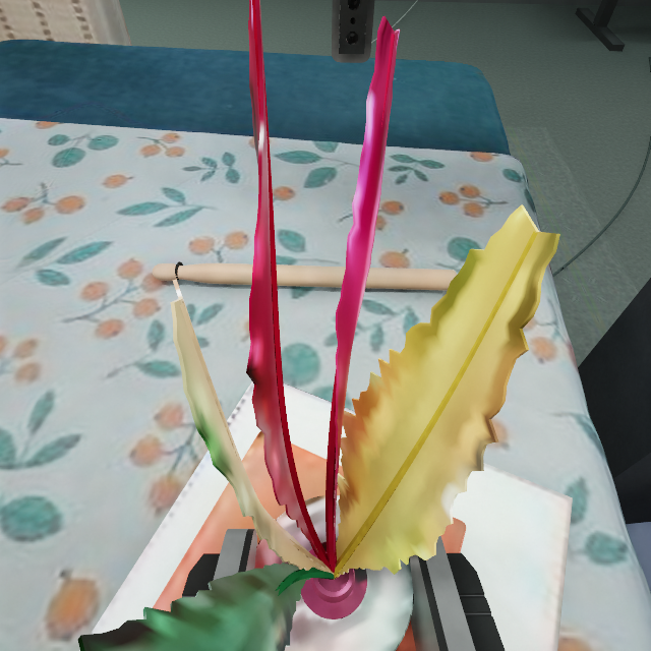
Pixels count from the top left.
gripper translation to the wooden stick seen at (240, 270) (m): 0.066 left, then 0.005 up, then 0.255 forward
